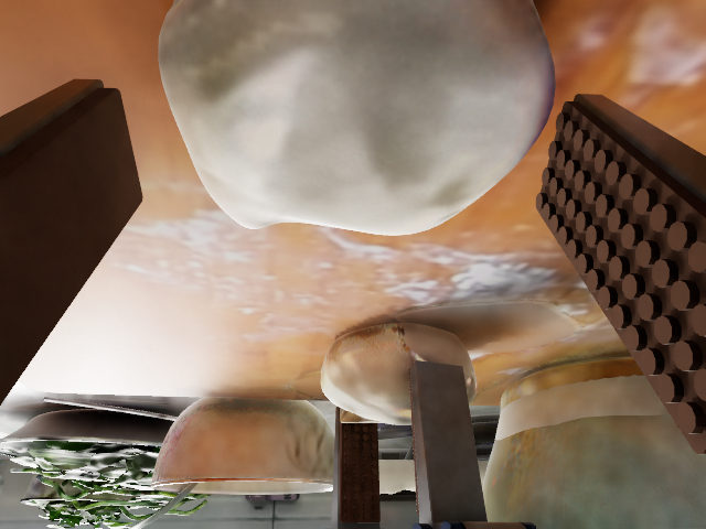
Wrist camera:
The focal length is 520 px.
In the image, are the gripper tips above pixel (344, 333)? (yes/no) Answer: yes
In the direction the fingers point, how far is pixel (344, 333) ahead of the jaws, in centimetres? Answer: 7.9 cm
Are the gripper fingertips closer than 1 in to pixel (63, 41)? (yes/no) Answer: no
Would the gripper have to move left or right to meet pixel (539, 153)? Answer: right
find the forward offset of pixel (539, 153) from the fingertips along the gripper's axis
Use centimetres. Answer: 2.1 cm
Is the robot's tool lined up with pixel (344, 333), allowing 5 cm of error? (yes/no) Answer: no
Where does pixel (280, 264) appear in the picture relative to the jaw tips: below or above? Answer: below
